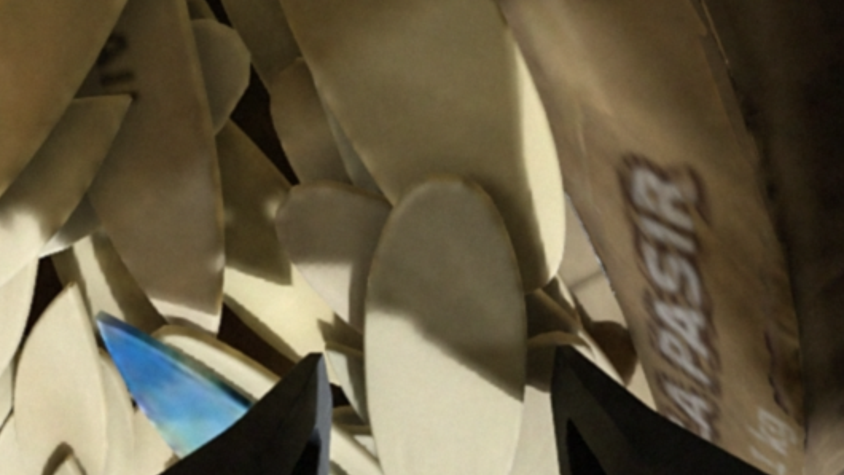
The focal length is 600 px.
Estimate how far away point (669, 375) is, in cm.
13.5
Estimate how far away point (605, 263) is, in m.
0.132
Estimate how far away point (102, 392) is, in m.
0.137
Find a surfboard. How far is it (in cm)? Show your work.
Pixel: (440, 343)
Opposite edges: (364, 369), (525, 369)
Size in pixels = 525 − 364 = 161 px
True size ≈ 3.2 cm
Depth = focal length × true size ÷ size in pixels = 600 × 3.2 ÷ 161 = 11.9 cm
